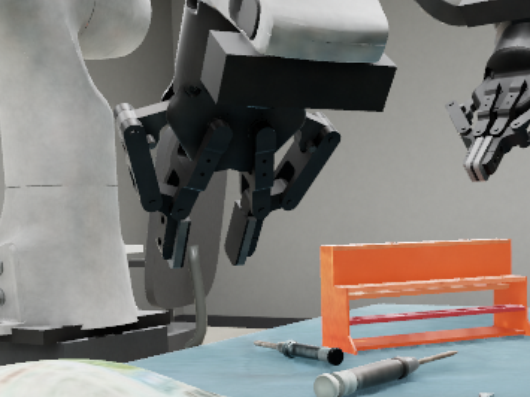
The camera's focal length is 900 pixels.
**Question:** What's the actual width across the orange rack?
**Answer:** around 0.087 metres

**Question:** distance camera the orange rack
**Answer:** around 0.750 metres

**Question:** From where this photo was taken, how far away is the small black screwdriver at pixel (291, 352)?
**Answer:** around 0.694 metres

